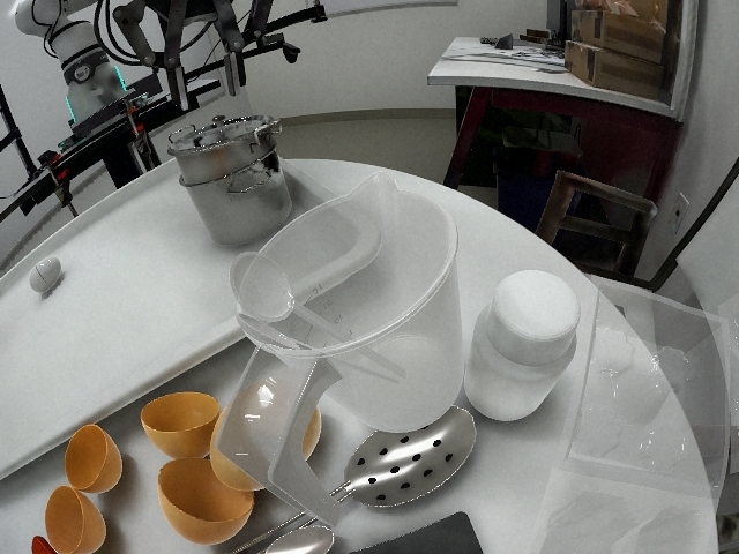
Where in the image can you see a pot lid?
[241, 126]

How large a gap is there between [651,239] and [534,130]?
2.508 feet

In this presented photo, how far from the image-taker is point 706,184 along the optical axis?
498 millimetres

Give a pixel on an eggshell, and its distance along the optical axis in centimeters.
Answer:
(223, 509), 12.4 centimeters

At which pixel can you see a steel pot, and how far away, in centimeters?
(248,209), 25.4 centimeters

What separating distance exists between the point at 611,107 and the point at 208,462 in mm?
1050

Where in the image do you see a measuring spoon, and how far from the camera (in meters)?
(278, 292), 0.126 meters

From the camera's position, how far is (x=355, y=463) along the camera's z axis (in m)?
0.137

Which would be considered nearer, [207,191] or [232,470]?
[232,470]

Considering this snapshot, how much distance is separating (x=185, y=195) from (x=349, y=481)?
40.9 cm

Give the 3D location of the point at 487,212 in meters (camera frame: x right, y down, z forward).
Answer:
(0.103, -0.056, 0.267)

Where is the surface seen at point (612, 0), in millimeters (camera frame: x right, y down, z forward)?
(603, -686, 426)

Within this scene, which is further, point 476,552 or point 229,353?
point 229,353

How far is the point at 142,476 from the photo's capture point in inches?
5.38

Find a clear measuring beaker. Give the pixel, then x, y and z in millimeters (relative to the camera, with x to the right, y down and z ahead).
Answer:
(372,268), at (1, -4, 157)

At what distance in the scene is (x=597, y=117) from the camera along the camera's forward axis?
662 millimetres

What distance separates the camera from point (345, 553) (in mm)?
108

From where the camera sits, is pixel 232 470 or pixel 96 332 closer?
pixel 232 470

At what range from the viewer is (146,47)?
0.154 metres

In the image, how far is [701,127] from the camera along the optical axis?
0.476 meters

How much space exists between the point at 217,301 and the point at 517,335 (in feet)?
0.683

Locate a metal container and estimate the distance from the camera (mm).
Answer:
[226,158], 220 mm

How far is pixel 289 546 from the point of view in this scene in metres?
0.103
